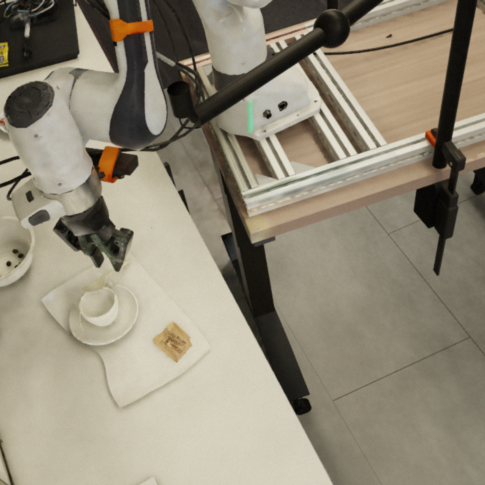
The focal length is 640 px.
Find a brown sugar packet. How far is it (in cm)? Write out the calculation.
Position in the image: (177, 348)
Edge pixels: (163, 352), (183, 330)
Size in the image = sqrt((183 - 163)^2 + (352 - 330)^2) = 30 px
True size ≈ 4.8 cm
Depth = focal length * true size / size in the image = 640 * 4.8 / 30 = 102.4 cm
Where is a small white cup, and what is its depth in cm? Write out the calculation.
Position in the image: (106, 307)
Edge pixels: (82, 316), (117, 298)
Size in the image = sqrt((117 - 82)^2 + (316 - 298)^2) = 39 px
True size ≈ 6.2 cm
Depth = focal length * true size / size in the image = 640 * 6.2 / 39 = 101.7 cm
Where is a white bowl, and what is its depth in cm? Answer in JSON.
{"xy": [2, 233], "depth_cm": 121.1}
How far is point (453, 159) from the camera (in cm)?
114.1
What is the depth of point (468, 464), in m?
1.684
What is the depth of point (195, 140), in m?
2.607
